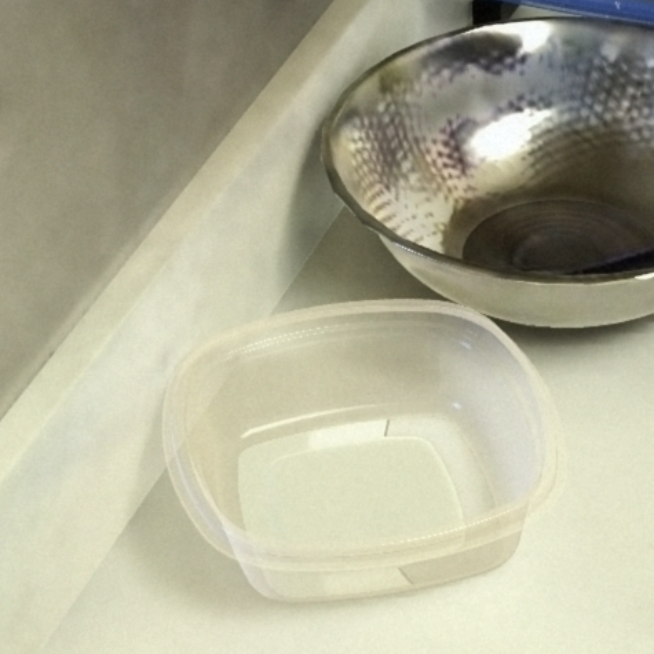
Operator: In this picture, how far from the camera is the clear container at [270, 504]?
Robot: Roughly 975 millimeters from the viewpoint.
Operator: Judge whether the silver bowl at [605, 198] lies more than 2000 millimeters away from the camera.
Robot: no
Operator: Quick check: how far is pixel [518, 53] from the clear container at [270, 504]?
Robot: My estimate is 348 millimeters.
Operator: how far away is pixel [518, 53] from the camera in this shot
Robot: Approximately 1175 millimeters.
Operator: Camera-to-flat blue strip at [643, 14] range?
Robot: It's 1156 millimeters away.
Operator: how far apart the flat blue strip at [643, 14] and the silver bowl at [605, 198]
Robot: Estimated: 108 millimeters.
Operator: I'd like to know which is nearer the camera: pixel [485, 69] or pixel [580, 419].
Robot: It's pixel [580, 419].
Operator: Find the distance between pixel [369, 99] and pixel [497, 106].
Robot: They're about 92 millimeters apart.
